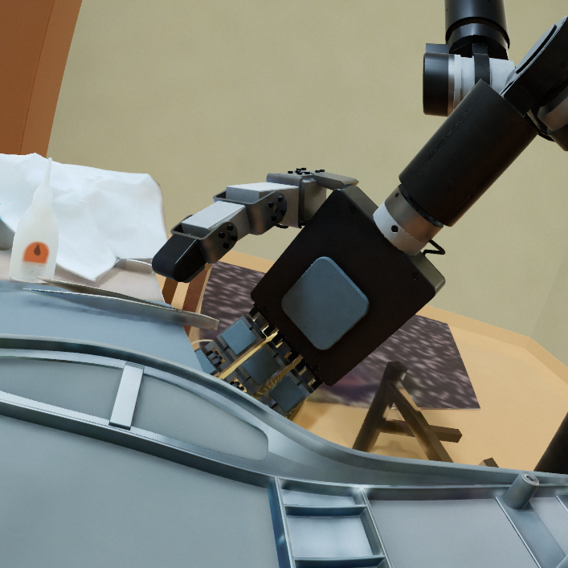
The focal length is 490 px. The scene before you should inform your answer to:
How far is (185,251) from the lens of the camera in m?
0.292

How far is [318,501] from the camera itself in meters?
0.175

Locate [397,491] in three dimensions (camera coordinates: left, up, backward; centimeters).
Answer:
(-4.7, -8.0, -18.0)

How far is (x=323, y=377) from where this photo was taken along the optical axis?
15.26 inches

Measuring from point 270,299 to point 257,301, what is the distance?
0.013 metres

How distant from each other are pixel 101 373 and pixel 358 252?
0.208 meters

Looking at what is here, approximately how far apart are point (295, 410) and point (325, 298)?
1131 millimetres

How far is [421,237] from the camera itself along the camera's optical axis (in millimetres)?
324

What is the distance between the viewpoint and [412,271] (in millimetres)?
329

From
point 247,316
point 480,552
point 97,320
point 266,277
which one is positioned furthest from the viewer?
point 247,316

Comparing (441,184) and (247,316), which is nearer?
(441,184)

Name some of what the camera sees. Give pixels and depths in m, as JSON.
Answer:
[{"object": "white glue bottle", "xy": [34, 237], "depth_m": 0.288}, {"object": "metal tweezers", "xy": [142, 306], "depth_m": 0.293}]

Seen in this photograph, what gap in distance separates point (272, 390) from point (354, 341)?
8.6cm

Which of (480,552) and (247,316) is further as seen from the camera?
(247,316)

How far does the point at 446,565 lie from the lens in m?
0.147

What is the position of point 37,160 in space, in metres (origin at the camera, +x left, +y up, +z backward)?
(0.190, 0.101, -0.345)

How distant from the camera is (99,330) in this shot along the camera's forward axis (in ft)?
0.859

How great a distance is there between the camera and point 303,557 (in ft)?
0.461
